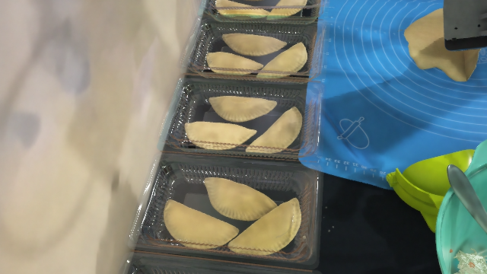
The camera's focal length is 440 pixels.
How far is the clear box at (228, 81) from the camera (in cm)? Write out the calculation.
Actual size ≈ 18.6 cm
Edge pixels: (177, 77), (323, 89)
Size in the image = √((323 - 177)² + (89 - 77)²) = 146 px
Depth = focal length · actual size / size in the image = 440 · 18.6 / 146 = 56.1 cm
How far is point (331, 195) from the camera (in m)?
0.482
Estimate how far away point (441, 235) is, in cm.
35.0
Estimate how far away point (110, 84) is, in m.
0.399
